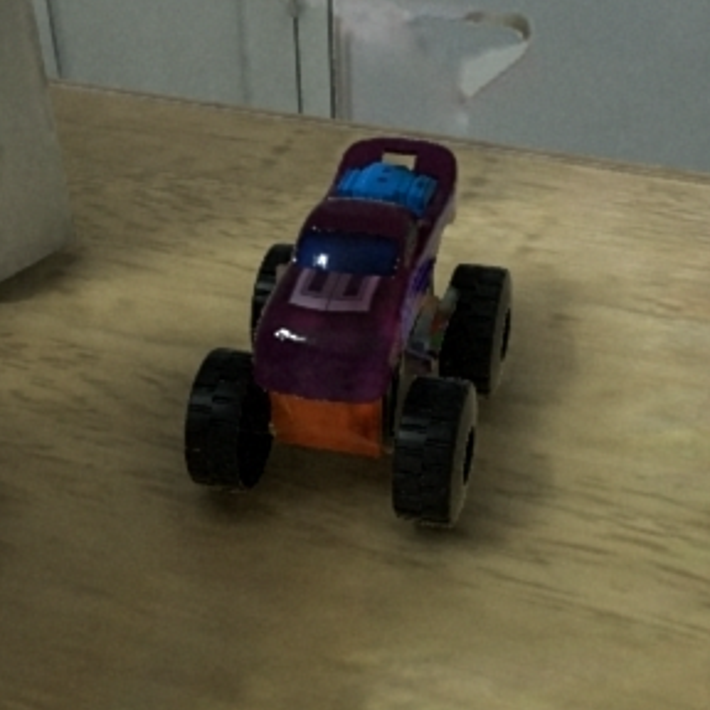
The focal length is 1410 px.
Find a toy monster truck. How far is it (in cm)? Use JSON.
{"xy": [361, 304], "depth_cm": 25.0}
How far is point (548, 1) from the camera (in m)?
1.252
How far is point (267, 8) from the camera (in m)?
1.406
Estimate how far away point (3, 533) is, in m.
0.272
